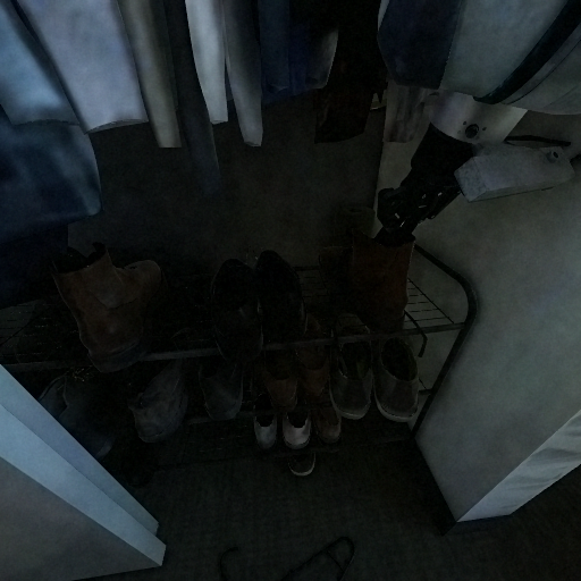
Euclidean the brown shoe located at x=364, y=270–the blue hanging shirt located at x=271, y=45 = 12.0 inches.
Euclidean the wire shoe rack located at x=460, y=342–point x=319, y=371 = 11.1 inches.
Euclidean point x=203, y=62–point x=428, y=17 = 7.4 inches.
